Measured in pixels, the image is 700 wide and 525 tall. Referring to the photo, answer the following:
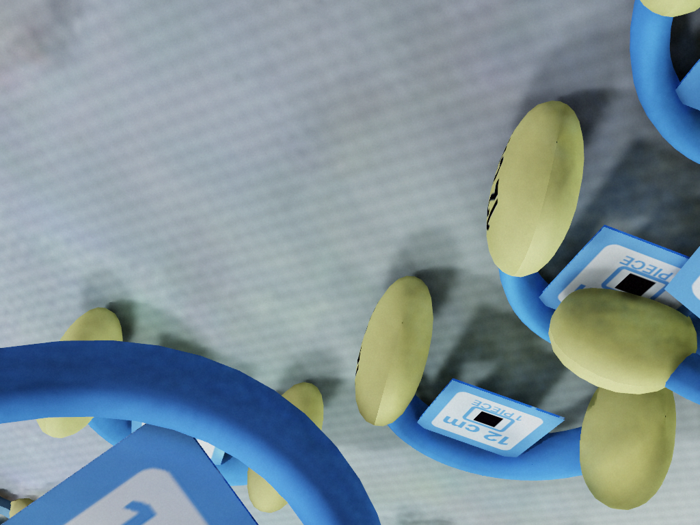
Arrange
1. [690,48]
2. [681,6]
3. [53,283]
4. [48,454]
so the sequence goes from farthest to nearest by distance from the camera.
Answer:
[48,454] > [53,283] > [690,48] > [681,6]

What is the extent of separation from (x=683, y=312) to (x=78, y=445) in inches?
11.40

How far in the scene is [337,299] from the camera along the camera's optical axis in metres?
0.300

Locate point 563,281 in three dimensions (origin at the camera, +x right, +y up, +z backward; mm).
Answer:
(67, -6, -250)

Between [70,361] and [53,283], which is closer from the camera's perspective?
[70,361]

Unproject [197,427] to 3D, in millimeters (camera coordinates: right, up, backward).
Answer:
(-19, -20, -98)

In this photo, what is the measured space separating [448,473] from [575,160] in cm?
18.7

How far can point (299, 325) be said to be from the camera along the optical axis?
31.2 cm

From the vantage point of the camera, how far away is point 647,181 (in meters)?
0.244

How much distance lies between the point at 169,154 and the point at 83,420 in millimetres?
111

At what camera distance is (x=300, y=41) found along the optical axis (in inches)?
9.35

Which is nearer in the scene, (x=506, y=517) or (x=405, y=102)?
(x=405, y=102)

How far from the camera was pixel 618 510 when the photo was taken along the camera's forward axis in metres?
0.344

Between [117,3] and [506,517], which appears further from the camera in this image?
[506,517]

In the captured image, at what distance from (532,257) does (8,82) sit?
0.600 ft

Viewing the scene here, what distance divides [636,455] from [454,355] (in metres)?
0.076

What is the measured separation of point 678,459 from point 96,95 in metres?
0.258

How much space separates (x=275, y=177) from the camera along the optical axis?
27.0 centimetres

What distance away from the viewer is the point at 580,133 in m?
0.215

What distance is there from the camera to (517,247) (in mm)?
204

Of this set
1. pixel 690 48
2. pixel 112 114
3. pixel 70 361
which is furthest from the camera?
pixel 112 114

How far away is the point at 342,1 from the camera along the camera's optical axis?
22.7cm

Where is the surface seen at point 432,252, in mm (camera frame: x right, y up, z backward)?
(29, 3, -277)
